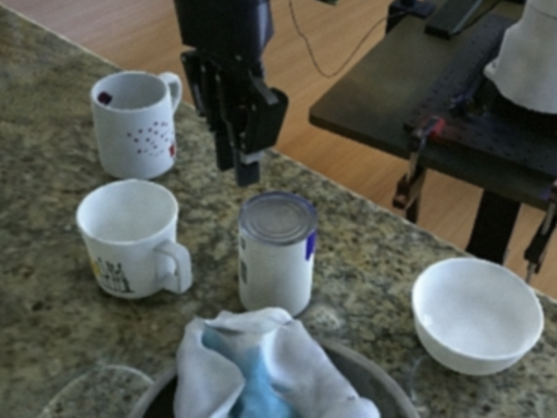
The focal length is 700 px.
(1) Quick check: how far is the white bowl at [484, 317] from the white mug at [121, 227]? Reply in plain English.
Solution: As the crow flies, the white bowl at [484, 317] to the white mug at [121, 227] is 39 cm.
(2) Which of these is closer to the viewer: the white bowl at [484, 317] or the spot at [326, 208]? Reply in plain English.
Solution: The nearer to the camera, of the white bowl at [484, 317] and the spot at [326, 208], is the white bowl at [484, 317].
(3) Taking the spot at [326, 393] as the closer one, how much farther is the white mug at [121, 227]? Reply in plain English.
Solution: The range offset of the white mug at [121, 227] beyond the spot at [326, 393] is 19 cm.
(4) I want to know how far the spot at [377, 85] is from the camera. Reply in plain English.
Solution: The estimated depth of the spot at [377, 85] from the camera is 115 cm.
